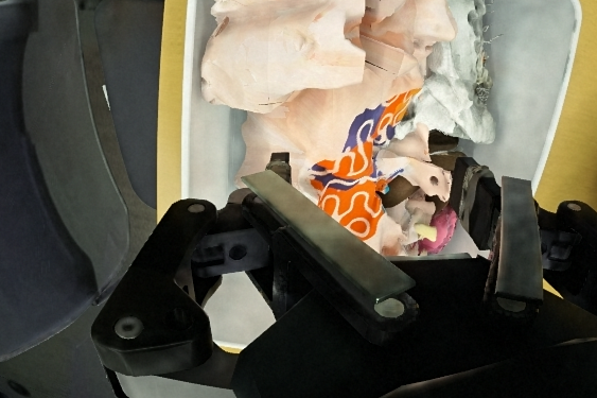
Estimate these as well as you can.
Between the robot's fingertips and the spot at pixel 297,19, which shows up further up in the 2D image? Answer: the spot at pixel 297,19
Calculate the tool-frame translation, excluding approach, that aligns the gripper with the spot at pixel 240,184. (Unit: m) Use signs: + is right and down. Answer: [-0.094, 0.130]
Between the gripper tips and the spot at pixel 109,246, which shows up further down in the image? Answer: the spot at pixel 109,246
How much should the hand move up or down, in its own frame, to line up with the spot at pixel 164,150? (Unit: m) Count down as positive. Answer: 0.107
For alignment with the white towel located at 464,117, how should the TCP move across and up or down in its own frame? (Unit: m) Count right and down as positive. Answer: [0.122, 0.033]
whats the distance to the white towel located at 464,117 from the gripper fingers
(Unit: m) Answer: 0.229
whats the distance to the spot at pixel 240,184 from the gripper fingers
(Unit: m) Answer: 0.292
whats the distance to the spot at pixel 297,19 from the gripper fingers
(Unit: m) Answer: 0.094
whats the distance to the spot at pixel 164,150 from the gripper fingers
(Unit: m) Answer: 0.356
